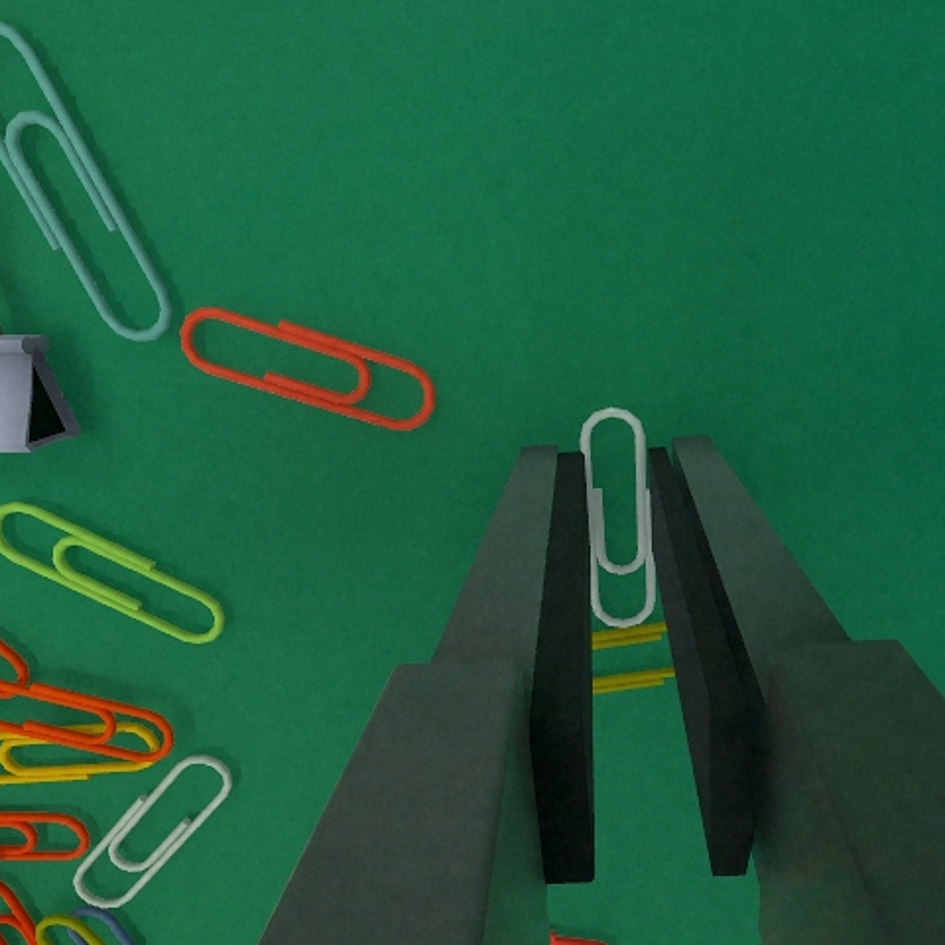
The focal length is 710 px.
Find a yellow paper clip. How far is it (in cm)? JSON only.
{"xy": [627, 678], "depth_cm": 8.8}
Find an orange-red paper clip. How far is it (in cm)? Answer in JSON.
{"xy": [8, 821], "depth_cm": 9.6}
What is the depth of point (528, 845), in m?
0.036
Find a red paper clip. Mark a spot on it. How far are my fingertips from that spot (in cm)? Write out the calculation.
Where the fingertips would meet: at (617, 496), depth ≈ 8.3 cm
Red paper clip: at (341, 353), depth ≈ 7.6 cm
Forward = object depth − fingertip depth = 7.6 − 8.3 = -0.7 cm
Right of the fingertips ≈ -3.0 cm
Down from the fingertips ≈ -1.5 cm
Straight-line distance = √(forward² + right² + down²) = √((-0.7)² + (-3.0)² + (-1.5)²) = 3.4 cm
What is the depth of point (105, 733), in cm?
9.0
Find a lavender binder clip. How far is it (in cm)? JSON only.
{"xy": [14, 384], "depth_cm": 7.3}
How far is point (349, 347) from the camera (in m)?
0.075
